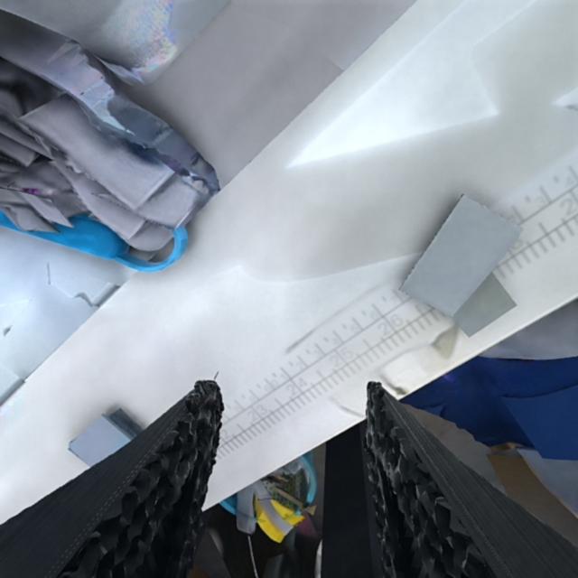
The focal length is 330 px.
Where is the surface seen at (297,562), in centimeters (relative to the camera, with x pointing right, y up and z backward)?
(2.8, -89.8, -110.1)

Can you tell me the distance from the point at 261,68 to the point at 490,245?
103 mm

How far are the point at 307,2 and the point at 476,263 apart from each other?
0.350 feet

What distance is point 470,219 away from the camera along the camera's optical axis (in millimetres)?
120

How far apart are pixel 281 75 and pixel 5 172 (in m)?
0.103

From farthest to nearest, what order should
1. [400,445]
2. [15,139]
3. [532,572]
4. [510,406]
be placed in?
1. [510,406]
2. [15,139]
3. [400,445]
4. [532,572]

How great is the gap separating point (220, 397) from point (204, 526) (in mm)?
464

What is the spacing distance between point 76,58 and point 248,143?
58 mm

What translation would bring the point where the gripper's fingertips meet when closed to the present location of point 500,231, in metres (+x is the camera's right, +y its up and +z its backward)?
(0.075, 0.053, -0.022)

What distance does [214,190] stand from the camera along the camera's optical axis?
132mm

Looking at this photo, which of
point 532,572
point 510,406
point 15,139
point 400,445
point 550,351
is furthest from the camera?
point 510,406

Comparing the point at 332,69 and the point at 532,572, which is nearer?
the point at 532,572

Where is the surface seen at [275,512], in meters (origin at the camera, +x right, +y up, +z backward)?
(-0.035, -0.561, -0.840)

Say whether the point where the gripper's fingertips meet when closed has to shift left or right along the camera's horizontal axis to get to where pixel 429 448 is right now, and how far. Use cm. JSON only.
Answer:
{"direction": "right", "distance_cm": 2.5}

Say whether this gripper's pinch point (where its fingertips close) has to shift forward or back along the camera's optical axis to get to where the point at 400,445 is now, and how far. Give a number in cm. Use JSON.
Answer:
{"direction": "back", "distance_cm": 3.0}

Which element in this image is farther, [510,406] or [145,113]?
[510,406]

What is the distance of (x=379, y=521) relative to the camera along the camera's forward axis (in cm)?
7.8

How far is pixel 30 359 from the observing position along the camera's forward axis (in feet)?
0.566

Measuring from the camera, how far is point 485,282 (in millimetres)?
128

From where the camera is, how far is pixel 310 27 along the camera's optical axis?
0.112m

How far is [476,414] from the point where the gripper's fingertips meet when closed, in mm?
183

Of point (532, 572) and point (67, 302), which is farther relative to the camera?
point (67, 302)

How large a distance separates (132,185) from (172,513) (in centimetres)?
9.9

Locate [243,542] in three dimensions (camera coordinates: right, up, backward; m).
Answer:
(-0.146, -0.808, -1.068)

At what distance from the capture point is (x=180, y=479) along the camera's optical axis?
0.222 feet

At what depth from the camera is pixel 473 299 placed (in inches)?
5.14

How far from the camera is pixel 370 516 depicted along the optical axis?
0.243 m
